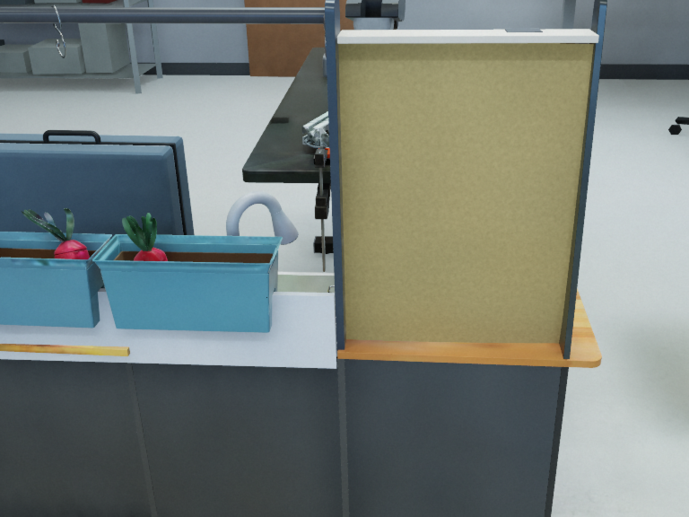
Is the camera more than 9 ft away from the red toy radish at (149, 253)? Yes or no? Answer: No
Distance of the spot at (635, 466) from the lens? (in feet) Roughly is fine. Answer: 6 ft
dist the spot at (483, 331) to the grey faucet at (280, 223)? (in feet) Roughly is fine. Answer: 1 ft
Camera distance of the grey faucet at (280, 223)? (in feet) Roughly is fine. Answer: 4 ft
